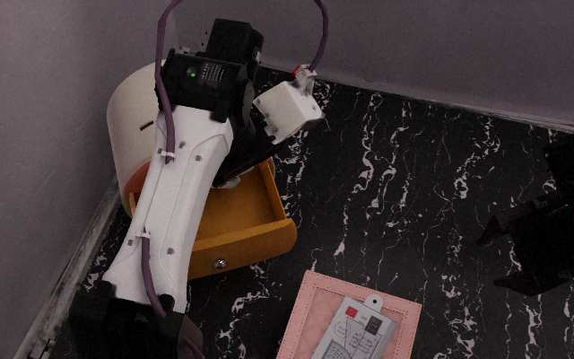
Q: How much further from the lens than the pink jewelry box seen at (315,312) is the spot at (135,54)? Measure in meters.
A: Something like 0.257m.
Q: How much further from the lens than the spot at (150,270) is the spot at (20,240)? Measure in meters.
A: Something like 0.437m.
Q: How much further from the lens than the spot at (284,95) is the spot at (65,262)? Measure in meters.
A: Something like 0.335m.
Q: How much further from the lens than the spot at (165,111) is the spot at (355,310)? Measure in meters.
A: Something like 0.332m.
